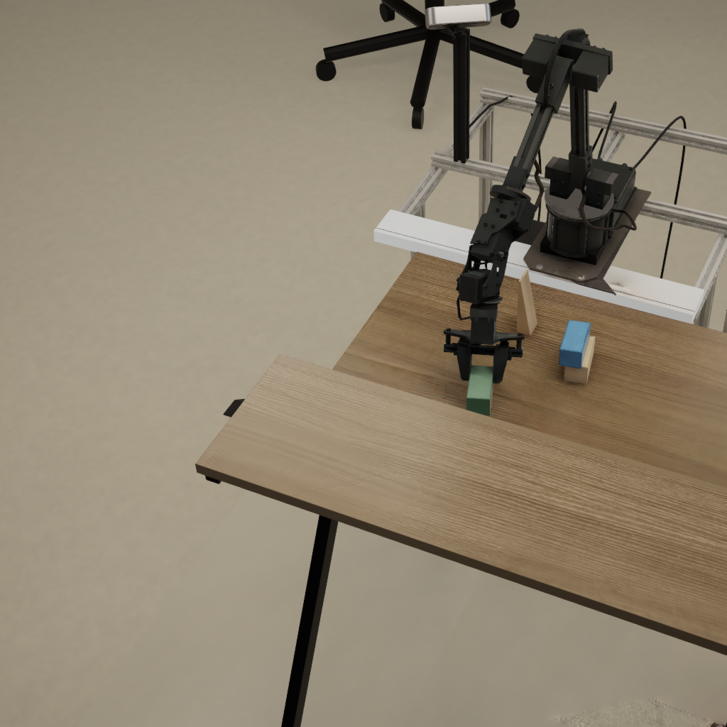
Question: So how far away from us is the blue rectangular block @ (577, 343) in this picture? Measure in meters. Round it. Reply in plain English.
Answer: The estimated depth of the blue rectangular block @ (577, 343) from the camera is 1.7 metres.

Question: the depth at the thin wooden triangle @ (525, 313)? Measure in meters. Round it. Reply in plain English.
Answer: The distance from the camera to the thin wooden triangle @ (525, 313) comes out to 1.8 metres.

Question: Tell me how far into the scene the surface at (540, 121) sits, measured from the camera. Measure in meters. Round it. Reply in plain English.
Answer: The range from the camera to the surface at (540, 121) is 1.7 metres.

